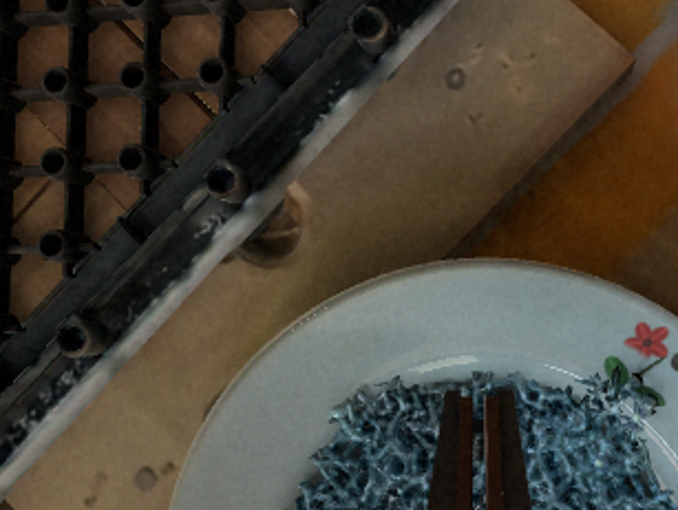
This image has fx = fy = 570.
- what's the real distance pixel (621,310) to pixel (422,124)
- Approximately 10.1 centimetres
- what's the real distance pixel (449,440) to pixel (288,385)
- Approximately 8.8 centimetres
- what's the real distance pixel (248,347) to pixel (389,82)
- Approximately 11.3 centimetres
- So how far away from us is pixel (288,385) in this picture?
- Approximately 19.7 centimetres
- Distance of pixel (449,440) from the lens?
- Approximately 11.9 centimetres
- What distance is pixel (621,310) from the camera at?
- Approximately 15.8 centimetres
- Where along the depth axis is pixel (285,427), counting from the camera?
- Approximately 19.9 centimetres
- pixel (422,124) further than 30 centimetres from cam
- No
